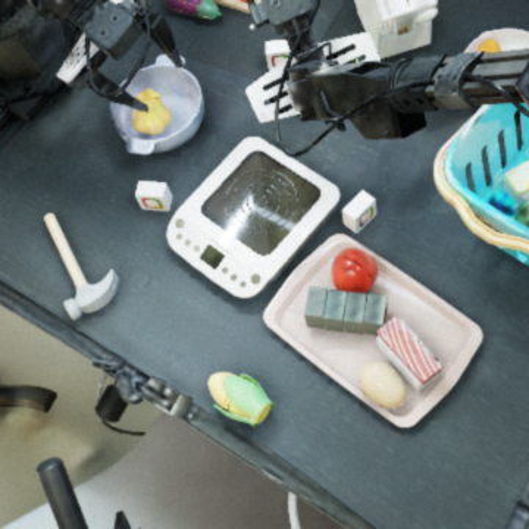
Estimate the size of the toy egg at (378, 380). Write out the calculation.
Real span ~ 5.8 cm
Edges: (363, 365), (401, 403)
Span in the image = sqrt((401 - 363)**2 + (403 - 365)**2) = 54 px
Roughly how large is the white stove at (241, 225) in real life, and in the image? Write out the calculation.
Real span ~ 18.5 cm
Edges: (201, 273), (298, 161)
Span in the image = sqrt((298 - 201)**2 + (273 - 161)**2) = 148 px
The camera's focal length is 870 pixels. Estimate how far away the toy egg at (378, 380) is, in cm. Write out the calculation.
Distance from the camera = focal length * real span / span in the image = 870 * 5.8 / 54 = 93.4 cm
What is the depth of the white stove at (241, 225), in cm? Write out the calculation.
Distance from the camera = focal length * real span / span in the image = 870 * 18.5 / 148 = 108.8 cm
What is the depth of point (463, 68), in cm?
69.5
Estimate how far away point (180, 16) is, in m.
1.255
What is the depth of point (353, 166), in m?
1.100
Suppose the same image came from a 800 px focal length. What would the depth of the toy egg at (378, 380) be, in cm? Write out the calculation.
Distance from the camera = focal length * real span / span in the image = 800 * 5.8 / 54 = 85.9 cm
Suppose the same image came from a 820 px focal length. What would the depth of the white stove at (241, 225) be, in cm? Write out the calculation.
Distance from the camera = focal length * real span / span in the image = 820 * 18.5 / 148 = 102.5 cm
